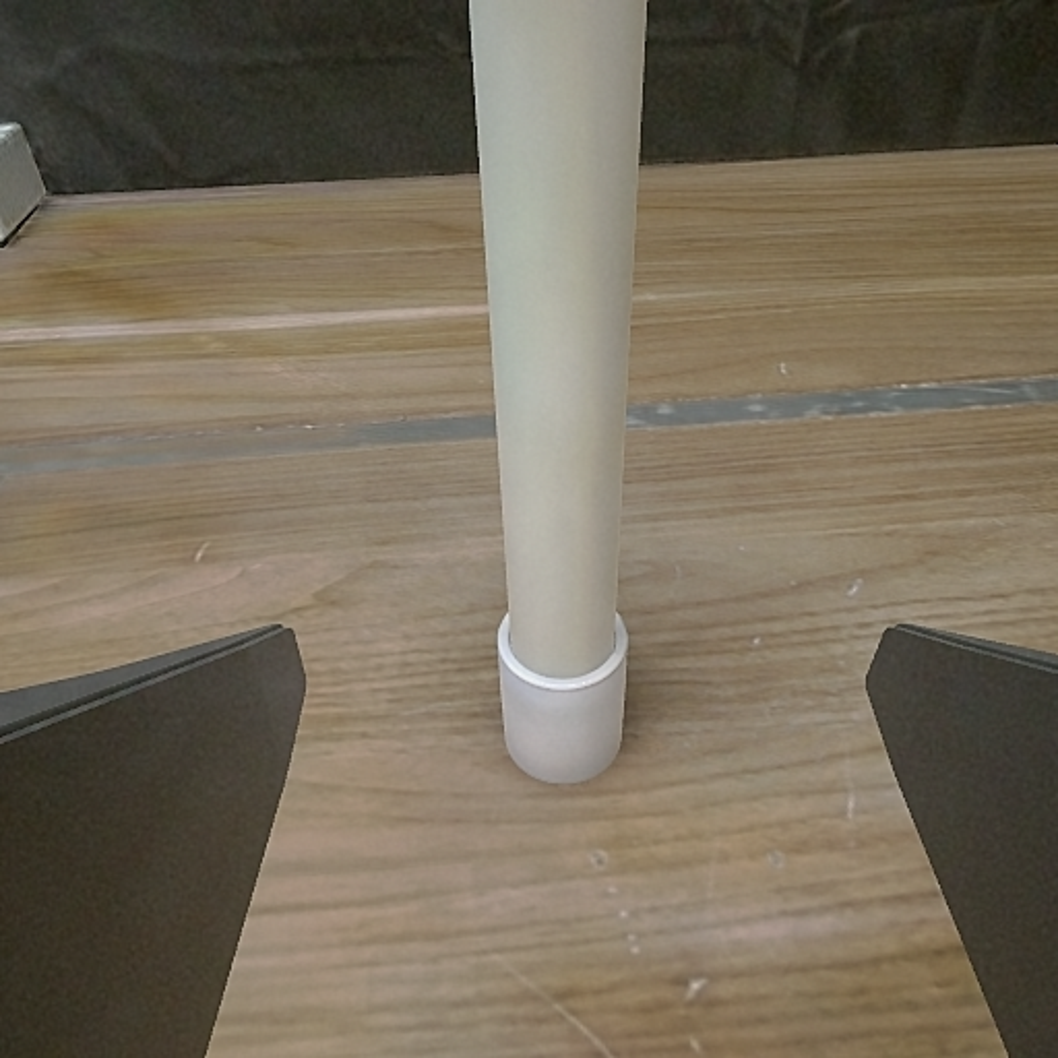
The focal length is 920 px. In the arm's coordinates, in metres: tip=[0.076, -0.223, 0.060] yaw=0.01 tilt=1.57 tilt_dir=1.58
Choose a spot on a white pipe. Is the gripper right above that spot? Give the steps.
White pipe: pixel (567, 480)
Where the gripper would land: (579, 1033)
Offset right in the image ≈ 0.000 m
Offset up in the image ≈ 0.066 m
Image right, in the arm's axes = (cos(yaw), sin(yaw)) = (cos(0.01), sin(0.01)) = (1.000, 0.010)
Image up, in the arm's axes = (-sin(yaw), cos(yaw)) = (-0.010, 1.000)
Move = offset right * image right + offset up * image up = 0.000 * (1.000, 0.010) + 0.066 * (-0.010, 1.000) = (-0.001, 0.066) m
Target = tip + move = (0.076, -0.223) + (-0.001, 0.066) = (0.075, -0.157) m
Distance to move = sqrt((-0.001)^2 + 0.066^2) = 0.066 m
Lined up (within 0.02 m)? 0.066 >= 0.02, so no
